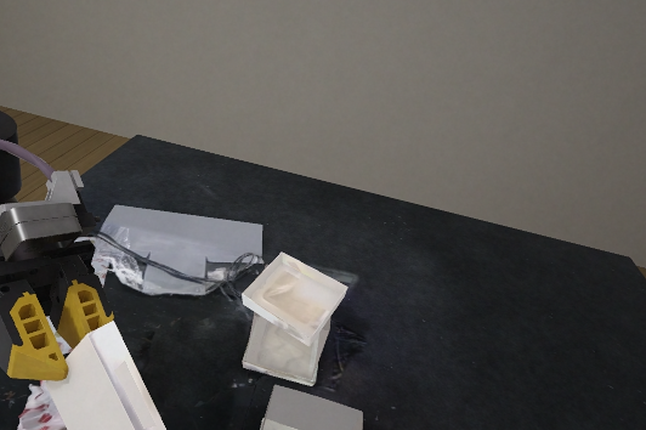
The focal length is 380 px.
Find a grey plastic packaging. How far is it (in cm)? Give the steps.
Position in the image: (166, 233)
Edge pixels: (98, 233), (262, 255)
Size in the image = sqrt((262 - 98)**2 + (255 - 233)**2) = 165 px
Real size ~ 29.7 cm
Distance = focal length * real size / size in the image = 380 * 29.7 / 165 = 68.4 cm
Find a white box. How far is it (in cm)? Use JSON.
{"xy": [249, 365], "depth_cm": 50.8}
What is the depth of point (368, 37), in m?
1.727
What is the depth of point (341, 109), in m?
1.953
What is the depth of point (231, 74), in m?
1.993
